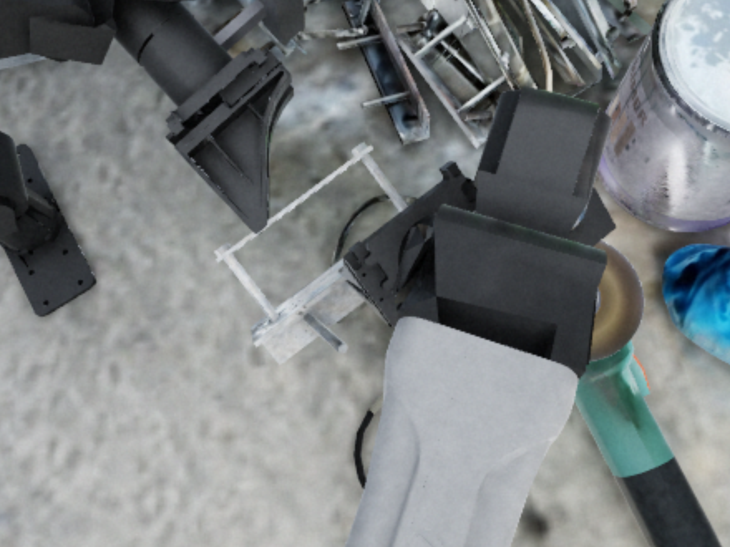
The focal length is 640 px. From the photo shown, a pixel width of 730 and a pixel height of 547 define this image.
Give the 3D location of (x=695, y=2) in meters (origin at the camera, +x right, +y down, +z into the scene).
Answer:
(0.260, -0.213, 0.503)

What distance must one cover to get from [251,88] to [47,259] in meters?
0.346

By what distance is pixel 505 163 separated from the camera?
0.291 meters

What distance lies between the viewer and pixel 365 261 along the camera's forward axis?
1.306 feet

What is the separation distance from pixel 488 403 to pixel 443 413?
1.5 centimetres

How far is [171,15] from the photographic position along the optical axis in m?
0.468

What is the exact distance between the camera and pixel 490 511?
197 millimetres

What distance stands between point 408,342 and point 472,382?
0.082 feet

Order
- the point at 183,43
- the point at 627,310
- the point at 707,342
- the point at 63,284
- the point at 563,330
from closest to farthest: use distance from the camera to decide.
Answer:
the point at 563,330
the point at 183,43
the point at 627,310
the point at 707,342
the point at 63,284

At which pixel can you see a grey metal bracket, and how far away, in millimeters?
(302, 309), 486 millimeters

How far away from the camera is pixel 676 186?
0.554 m

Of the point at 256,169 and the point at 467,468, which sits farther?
the point at 256,169

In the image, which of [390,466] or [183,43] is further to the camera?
[183,43]

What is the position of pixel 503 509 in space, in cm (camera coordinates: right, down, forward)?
(4.2, 7.1, 19.7)

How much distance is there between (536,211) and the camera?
0.288m

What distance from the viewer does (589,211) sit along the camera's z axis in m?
0.399

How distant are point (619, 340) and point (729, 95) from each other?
0.201 m

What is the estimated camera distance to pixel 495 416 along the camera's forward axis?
0.209 m
